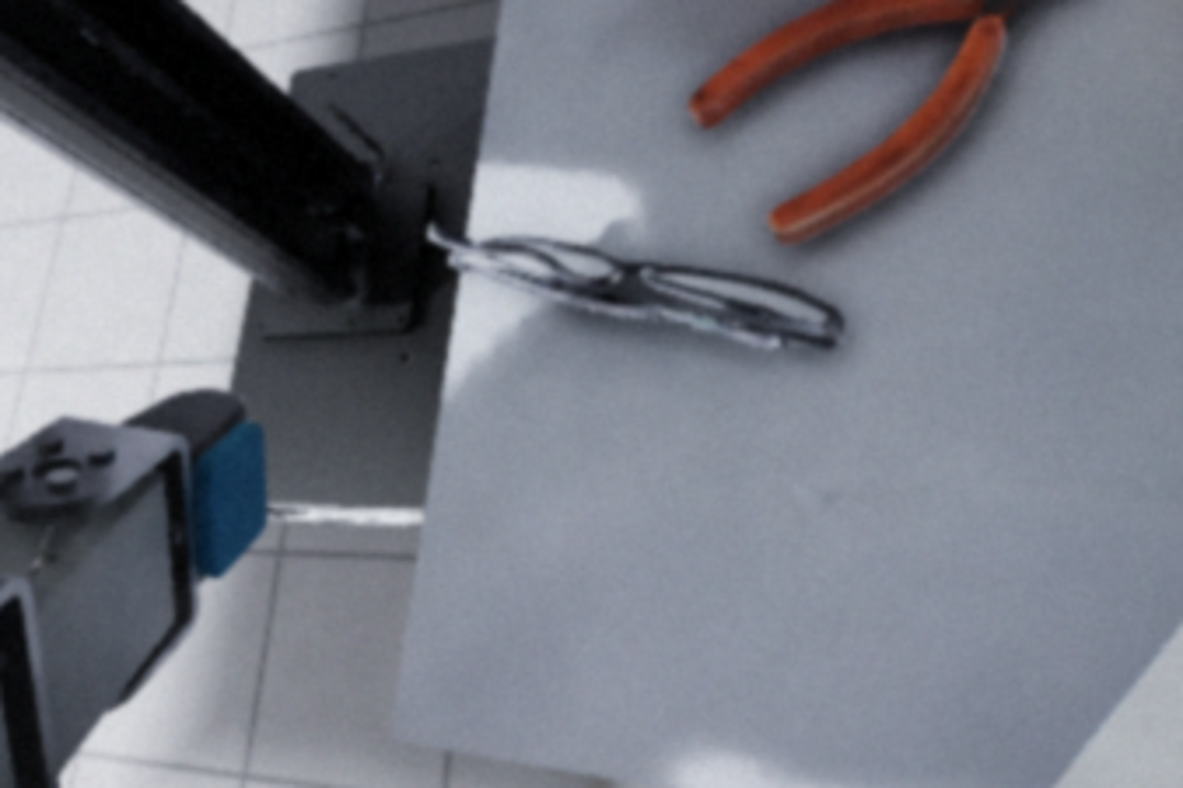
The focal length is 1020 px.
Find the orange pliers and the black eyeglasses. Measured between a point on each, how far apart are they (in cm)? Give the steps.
Orange pliers: at (803, 218), depth ≈ 31.0 cm
Black eyeglasses: at (530, 253), depth ≈ 31.9 cm
Offset in the image plane ≈ 8.3 cm
Depth offset = 31.9 - 31.0 = 0.9 cm
Total distance = sqrt(offset in the image plane^2 + depth offset^2) = sqrt(8.3^2 + 0.9^2) = 8.3 cm
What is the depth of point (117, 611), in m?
0.14
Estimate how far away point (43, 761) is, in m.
0.12
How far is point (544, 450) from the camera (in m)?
0.33
